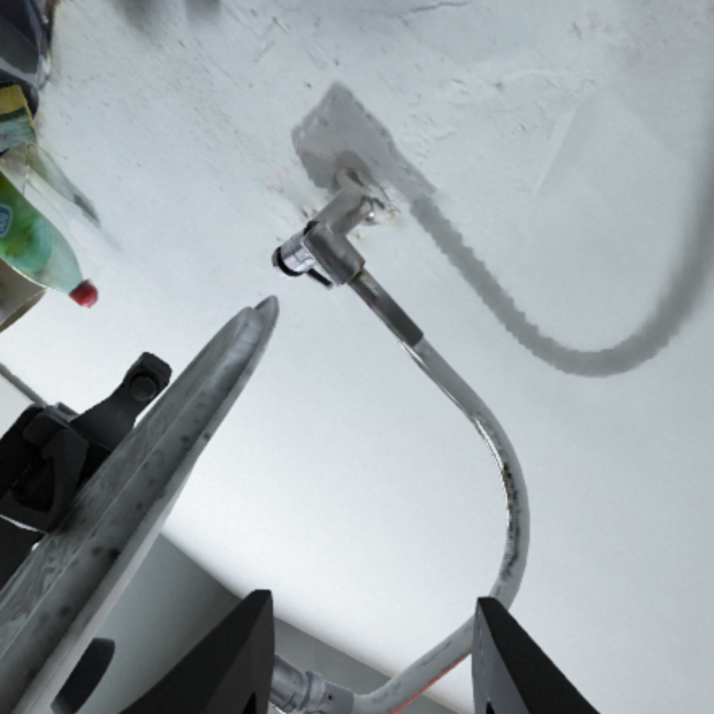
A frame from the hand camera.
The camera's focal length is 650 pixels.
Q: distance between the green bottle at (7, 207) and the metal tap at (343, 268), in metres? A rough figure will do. 0.51 meters.
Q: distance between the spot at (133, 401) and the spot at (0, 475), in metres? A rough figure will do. 0.10 meters.
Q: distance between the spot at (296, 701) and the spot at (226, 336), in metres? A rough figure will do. 0.20 meters.
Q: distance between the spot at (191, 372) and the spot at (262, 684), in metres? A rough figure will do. 0.26 meters.
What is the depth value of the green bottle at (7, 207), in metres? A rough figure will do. 0.73 meters.
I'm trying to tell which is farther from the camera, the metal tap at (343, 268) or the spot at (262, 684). The metal tap at (343, 268).
